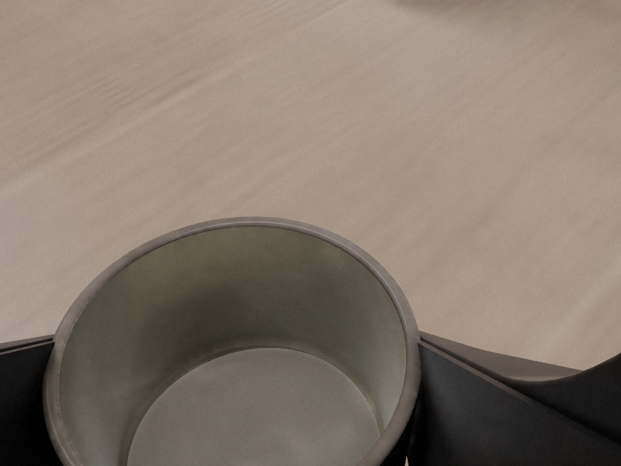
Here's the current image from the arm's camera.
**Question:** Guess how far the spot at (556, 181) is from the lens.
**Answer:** Around 26.4cm.

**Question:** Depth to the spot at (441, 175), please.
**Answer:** Around 26.8cm.

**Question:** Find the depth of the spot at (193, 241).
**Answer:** Around 12.4cm.

